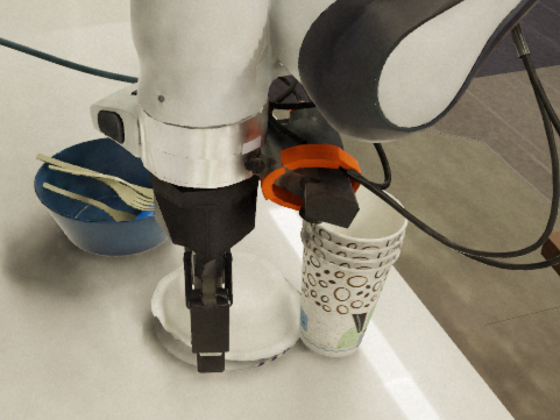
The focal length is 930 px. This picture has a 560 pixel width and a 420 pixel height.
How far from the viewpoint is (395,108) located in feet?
1.728

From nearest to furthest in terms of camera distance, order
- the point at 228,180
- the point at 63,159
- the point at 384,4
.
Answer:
the point at 384,4
the point at 228,180
the point at 63,159

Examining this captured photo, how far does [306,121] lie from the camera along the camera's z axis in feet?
2.228

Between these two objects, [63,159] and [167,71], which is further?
[63,159]

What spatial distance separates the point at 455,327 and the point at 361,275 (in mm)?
1493

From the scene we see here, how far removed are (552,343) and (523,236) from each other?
43.6 cm

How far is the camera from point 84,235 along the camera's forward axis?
95.2cm

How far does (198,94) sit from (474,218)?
7.005 ft

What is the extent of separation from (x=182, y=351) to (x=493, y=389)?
1346 millimetres

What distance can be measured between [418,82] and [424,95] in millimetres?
11

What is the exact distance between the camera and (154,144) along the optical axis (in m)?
0.605

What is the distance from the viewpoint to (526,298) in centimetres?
233.0

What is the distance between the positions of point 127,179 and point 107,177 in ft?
0.229

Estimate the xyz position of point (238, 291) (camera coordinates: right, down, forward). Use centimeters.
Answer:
(-3.9, 7.6, 86.9)

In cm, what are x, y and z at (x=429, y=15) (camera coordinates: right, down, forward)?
(8.2, -10.7, 51.1)

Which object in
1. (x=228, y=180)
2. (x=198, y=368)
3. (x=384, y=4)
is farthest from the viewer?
(x=198, y=368)

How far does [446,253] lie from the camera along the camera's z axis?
2.480 m

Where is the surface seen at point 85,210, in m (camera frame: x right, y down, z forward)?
(-0.221, 0.000, 1.054)

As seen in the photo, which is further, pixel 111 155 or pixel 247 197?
pixel 111 155

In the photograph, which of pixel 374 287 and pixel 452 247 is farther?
pixel 374 287

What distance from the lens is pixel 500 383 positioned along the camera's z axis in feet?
6.810

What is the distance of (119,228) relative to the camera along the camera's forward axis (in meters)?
0.933

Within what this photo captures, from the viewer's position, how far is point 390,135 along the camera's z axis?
549mm
